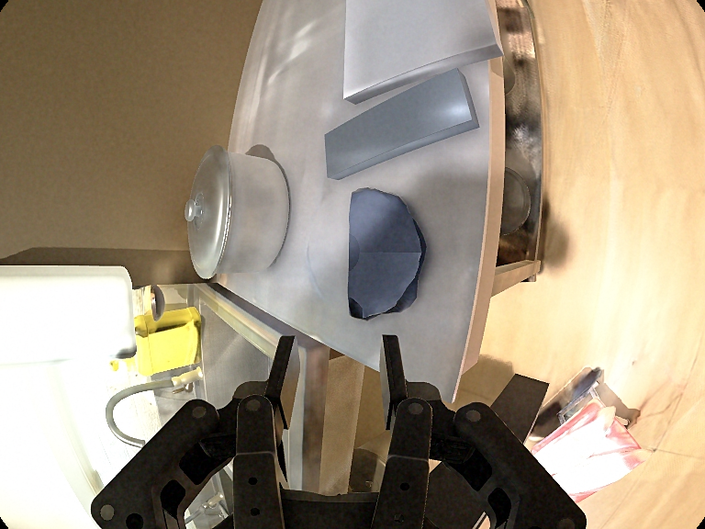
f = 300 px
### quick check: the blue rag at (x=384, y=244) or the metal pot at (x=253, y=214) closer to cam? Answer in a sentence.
Measured from the camera, the closer of the blue rag at (x=384, y=244) and the metal pot at (x=253, y=214) is the blue rag.

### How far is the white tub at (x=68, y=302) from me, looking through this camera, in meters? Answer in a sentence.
Measured from the camera, the white tub at (x=68, y=302) is 0.281 meters away.

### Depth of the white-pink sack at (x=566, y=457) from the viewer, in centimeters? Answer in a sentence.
The estimated depth of the white-pink sack at (x=566, y=457) from the camera is 51.4 centimeters.

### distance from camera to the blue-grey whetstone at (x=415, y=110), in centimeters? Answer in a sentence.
The blue-grey whetstone at (x=415, y=110) appears at a camera distance of 21.7 centimeters.

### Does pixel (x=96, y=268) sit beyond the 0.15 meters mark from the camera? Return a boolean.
True

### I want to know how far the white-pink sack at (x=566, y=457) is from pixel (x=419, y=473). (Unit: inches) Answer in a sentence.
Going straight from the white-pink sack at (x=566, y=457) to pixel (x=419, y=473) covers 32.6 inches.

